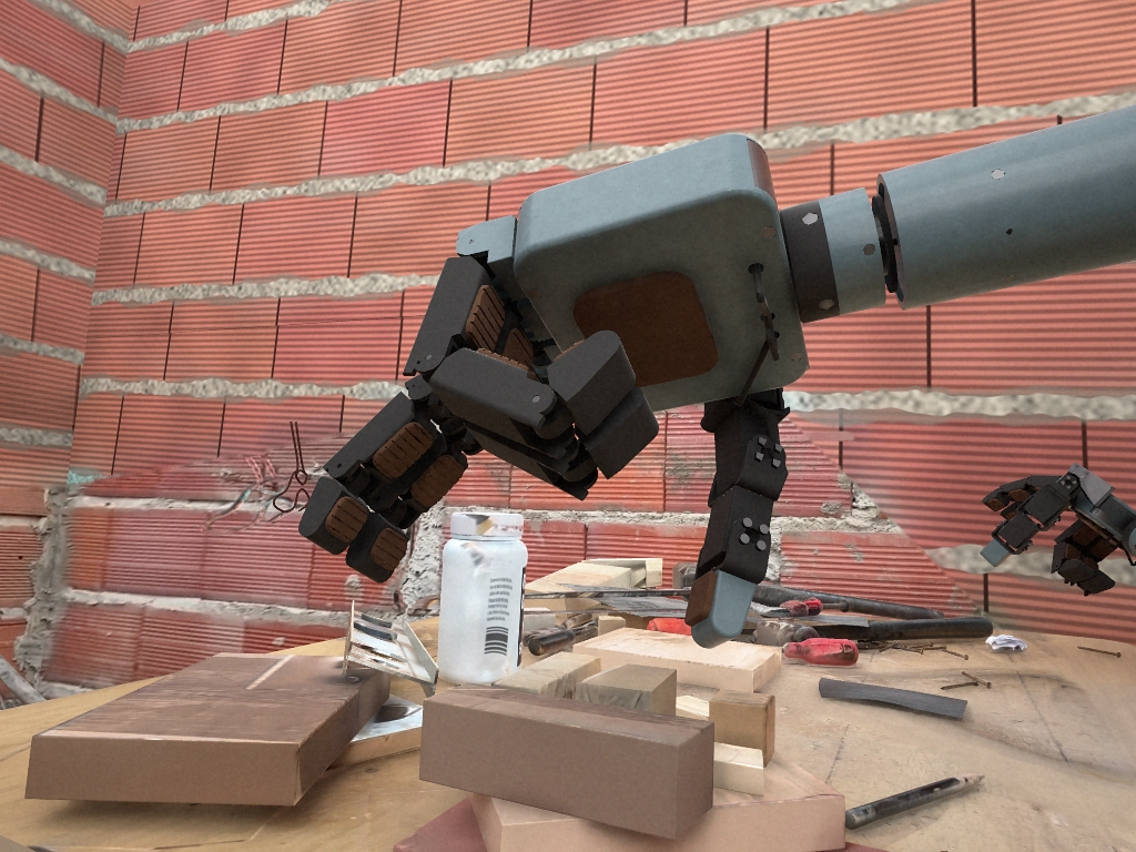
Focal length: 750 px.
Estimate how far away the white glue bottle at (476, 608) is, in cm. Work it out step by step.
True size ~ 7.1 cm
Edge pixels: (440, 607), (523, 611)
Size in the image = sqrt((523 - 440)**2 + (611 - 607)**2) = 83 px
Distance = focal length * true size / size in the image = 750 * 7.1 / 83 = 64.2 cm
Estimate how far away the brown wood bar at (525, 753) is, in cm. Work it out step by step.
True size ~ 12.3 cm
Edge pixels: (421, 737), (713, 784)
Size in the image = sqrt((713 - 421)**2 + (784 - 737)**2) = 296 px
Distance = focal length * true size / size in the image = 750 * 12.3 / 296 = 31.2 cm
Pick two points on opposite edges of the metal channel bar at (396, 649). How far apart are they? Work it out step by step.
True size ~ 6.1 cm
Edge pixels: (346, 637), (432, 659)
Size in the image = sqrt((432 - 346)**2 + (659 - 637)**2) = 89 px
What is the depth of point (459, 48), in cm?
161.4
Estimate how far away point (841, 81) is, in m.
1.294
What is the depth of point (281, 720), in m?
0.385
